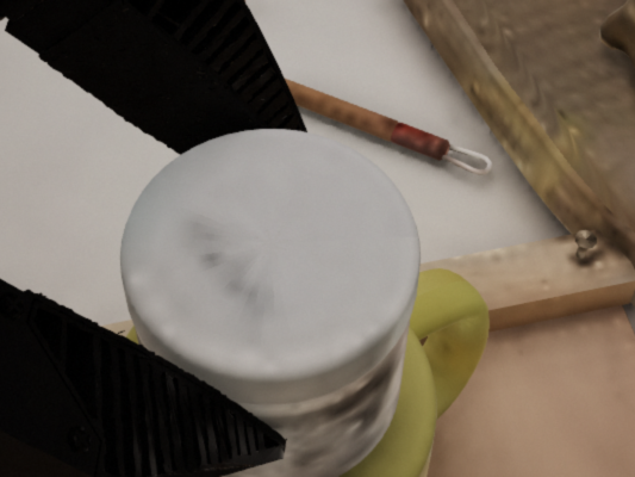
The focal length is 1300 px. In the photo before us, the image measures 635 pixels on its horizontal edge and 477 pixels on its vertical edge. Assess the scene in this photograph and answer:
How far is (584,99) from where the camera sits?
454 millimetres

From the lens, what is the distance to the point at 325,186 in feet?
0.86

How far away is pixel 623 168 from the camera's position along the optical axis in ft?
1.44

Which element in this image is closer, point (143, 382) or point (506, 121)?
point (143, 382)

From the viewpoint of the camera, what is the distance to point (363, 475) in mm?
298

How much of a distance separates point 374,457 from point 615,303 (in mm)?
164

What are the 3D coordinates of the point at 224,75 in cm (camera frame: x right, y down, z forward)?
(-1.9, -3.4, 26.9)

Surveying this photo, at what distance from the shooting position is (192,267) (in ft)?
0.83

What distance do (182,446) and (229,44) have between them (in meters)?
0.09

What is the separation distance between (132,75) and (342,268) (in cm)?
6.1

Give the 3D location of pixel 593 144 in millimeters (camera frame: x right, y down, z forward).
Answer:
(94, -32, 443)

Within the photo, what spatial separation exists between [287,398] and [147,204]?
0.05m

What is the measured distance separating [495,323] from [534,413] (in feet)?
0.11

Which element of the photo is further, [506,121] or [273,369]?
[506,121]

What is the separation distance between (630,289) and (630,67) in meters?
0.09

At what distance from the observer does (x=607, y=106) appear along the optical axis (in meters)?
0.45

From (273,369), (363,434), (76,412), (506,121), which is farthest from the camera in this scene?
(506,121)

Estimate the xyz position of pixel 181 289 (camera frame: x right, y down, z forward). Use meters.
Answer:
(-0.026, 0.010, 0.249)

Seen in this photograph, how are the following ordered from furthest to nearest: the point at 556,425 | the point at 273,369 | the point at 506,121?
the point at 506,121
the point at 556,425
the point at 273,369

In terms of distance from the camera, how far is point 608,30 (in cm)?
45.4

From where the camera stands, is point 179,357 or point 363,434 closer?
point 179,357

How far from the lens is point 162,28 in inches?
10.40

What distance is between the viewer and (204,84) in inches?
10.52
